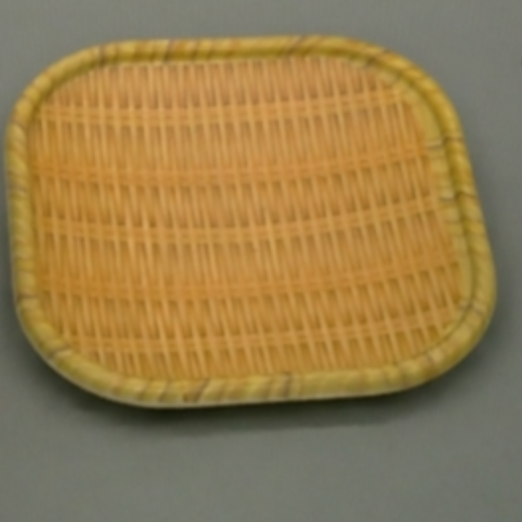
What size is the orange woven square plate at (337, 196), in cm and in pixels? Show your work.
True span ≈ 19.9 cm
Opposite edges: (10, 233), (478, 203)
Apparent span = √((478 - 10)² + (233 - 203)²) = 469 px
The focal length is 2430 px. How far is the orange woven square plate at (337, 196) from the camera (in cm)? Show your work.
Depth = focal length · true span / apparent span = 2430 · 19.9 / 469 = 103.1 cm
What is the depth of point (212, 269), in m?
1.031
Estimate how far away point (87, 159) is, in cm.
105.6
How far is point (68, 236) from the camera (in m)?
1.022
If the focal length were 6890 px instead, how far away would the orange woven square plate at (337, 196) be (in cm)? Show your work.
Depth = focal length · true span / apparent span = 6890 · 19.9 / 469 = 292.3 cm
